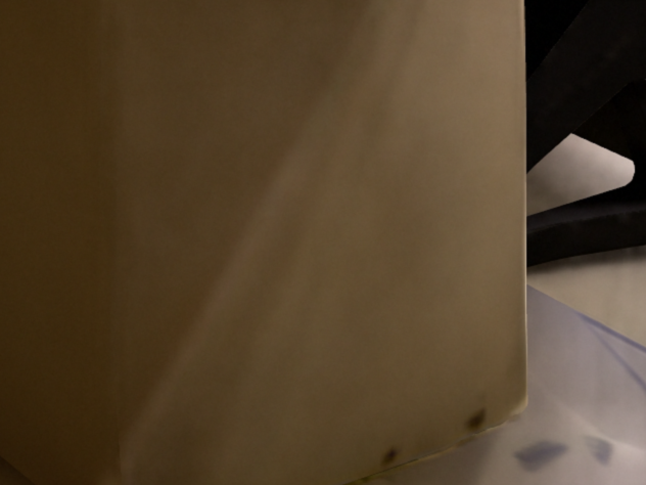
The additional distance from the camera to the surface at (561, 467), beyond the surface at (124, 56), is 6.0 centimeters.
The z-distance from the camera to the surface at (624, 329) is 46.4 centimeters.
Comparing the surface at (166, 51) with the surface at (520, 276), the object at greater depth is the surface at (520, 276).
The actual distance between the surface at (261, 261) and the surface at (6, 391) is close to 6.1 centimeters.
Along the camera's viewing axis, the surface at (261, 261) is 37.3 centimeters out.
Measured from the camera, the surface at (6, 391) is 40.1 centimeters away.
